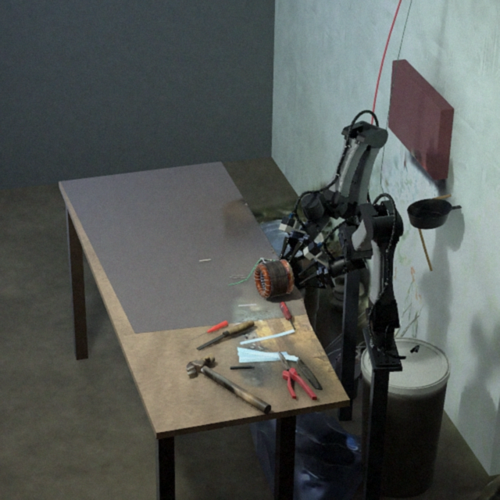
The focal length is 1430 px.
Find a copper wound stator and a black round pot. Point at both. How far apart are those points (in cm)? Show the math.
Copper wound stator: at (274, 281), depth ~ 432.5 cm
Black round pot: at (433, 213), depth ~ 476.0 cm
Offset in the image plane ~ 58.0 cm
Depth offset = 476.0 - 432.5 = 43.5 cm
Distance = sqrt(offset in the image plane**2 + depth offset**2) = sqrt(58.0**2 + 43.5**2) = 72.5 cm
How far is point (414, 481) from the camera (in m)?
4.661
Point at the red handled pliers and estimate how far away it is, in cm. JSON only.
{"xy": [287, 376], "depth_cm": 401.0}
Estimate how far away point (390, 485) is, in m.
4.667
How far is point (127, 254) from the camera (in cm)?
460.3
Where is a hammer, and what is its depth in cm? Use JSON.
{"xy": [202, 369], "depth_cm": 402.4}
